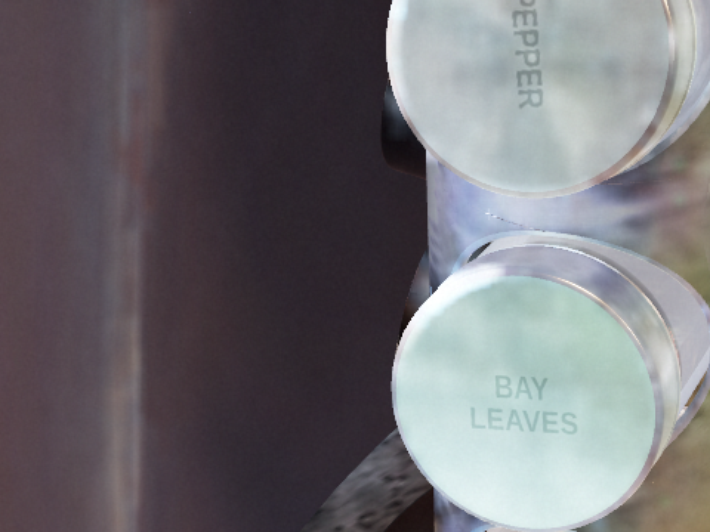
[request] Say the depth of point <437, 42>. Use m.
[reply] 0.359 m
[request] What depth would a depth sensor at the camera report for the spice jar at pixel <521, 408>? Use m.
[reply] 0.381 m
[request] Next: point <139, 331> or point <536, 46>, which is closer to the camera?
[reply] point <536, 46>
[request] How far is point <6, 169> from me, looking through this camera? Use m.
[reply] 0.437 m
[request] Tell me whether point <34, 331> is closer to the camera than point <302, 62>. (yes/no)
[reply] yes
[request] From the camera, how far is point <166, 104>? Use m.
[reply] 0.541 m
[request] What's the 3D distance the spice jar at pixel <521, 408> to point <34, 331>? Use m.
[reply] 0.104 m
